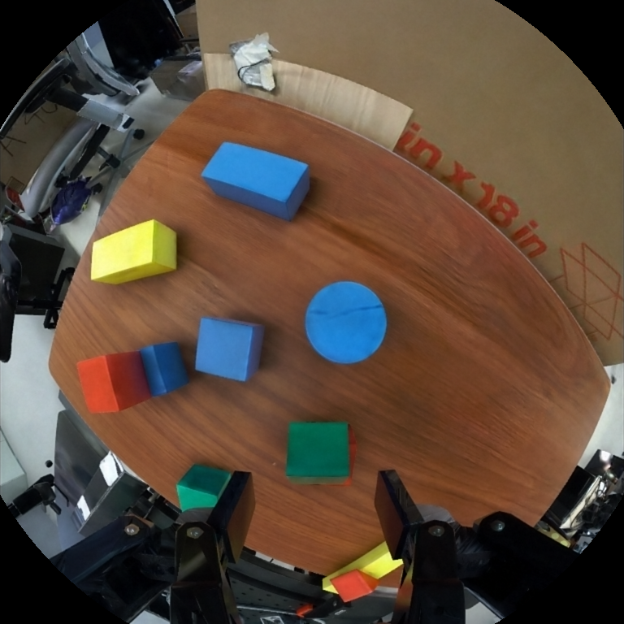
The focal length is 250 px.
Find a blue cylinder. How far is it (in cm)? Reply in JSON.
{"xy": [357, 316], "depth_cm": 8.7}
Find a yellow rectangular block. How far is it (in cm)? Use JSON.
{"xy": [149, 252], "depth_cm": 12.2}
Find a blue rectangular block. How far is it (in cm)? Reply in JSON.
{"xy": [245, 175], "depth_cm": 12.4}
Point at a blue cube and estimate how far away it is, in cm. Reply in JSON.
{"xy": [219, 351], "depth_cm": 12.0}
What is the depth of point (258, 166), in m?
0.124
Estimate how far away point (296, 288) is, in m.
0.150
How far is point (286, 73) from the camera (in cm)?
14.1
